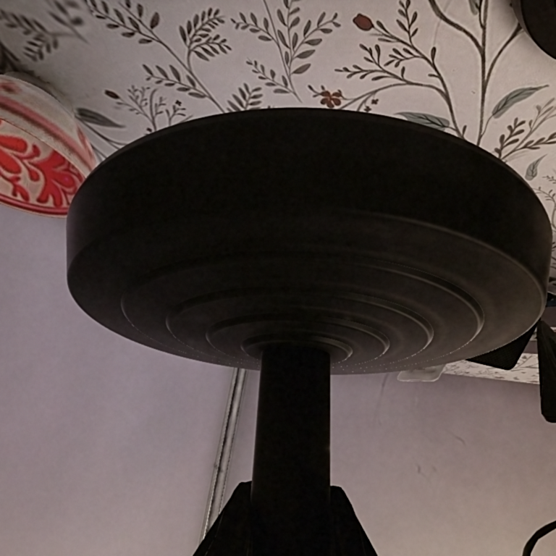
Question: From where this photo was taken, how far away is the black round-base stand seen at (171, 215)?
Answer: 5.6 cm

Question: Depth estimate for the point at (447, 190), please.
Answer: 5.5 cm

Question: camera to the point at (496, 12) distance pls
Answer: 17.4 cm

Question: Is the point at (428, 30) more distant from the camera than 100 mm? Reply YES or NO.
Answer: YES

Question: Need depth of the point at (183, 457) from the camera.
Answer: 76.0 cm

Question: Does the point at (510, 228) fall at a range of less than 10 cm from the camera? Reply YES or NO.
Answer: YES

